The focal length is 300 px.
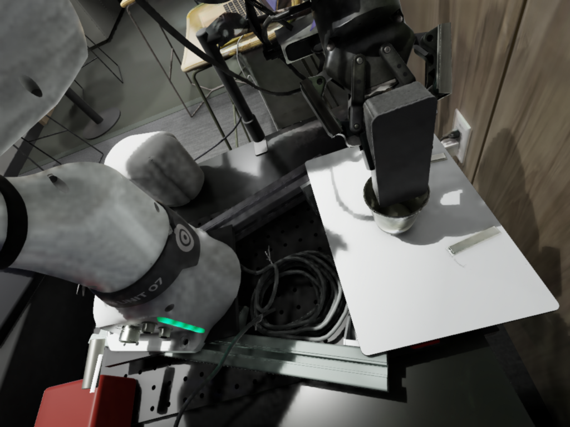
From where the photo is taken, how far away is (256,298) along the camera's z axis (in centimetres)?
41.4

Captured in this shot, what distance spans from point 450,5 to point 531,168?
430 mm

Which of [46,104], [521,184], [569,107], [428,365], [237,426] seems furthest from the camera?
[521,184]

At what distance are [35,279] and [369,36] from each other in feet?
1.773

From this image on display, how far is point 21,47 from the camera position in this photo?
179mm

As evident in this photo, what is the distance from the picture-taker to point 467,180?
398 mm

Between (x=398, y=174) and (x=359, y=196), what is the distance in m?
0.131

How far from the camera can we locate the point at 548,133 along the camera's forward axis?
51.6 cm

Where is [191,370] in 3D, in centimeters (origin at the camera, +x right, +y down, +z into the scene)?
(-13.0, 21.9, 41.8)

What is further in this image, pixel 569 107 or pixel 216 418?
pixel 569 107

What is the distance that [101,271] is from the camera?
0.270 metres

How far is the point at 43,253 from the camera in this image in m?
0.229

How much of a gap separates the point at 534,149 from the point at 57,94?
28.46 inches

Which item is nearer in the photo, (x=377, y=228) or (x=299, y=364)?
(x=299, y=364)

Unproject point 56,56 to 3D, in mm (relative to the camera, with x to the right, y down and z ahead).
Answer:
(-151, -104, 199)

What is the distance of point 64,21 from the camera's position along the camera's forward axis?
19.6 centimetres

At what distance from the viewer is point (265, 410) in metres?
0.372
